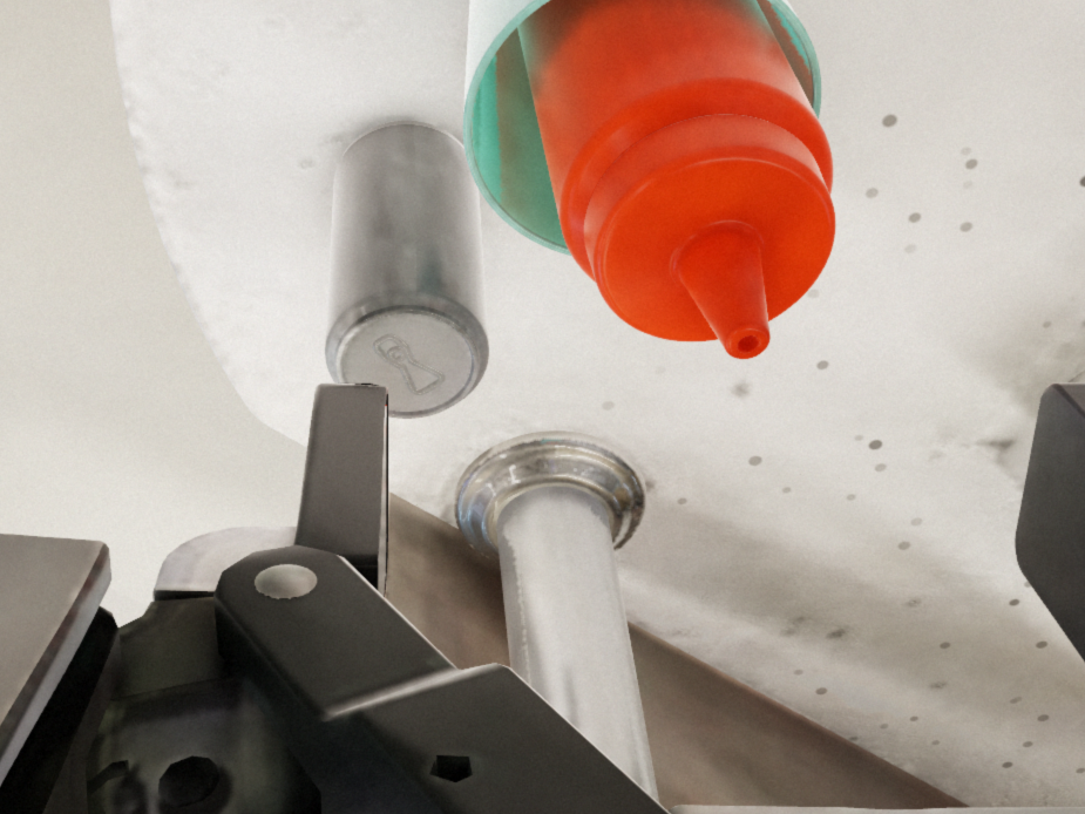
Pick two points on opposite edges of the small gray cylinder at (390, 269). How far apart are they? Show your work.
Actual span ≈ 2.6 cm
Opposite edges: (329, 269), (484, 269)
Span in the image = 484 - 329 = 155 px
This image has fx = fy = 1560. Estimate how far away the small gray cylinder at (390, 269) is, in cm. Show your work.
Distance from the camera = focal length * actual span / span in the image = 1560 * 2.6 / 155 = 26.2 cm
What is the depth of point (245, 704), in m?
0.12
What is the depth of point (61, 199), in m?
0.97
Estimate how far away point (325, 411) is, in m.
0.15
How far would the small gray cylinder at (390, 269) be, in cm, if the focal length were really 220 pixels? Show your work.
Distance from the camera = focal length * actual span / span in the image = 220 * 2.6 / 155 = 3.7 cm
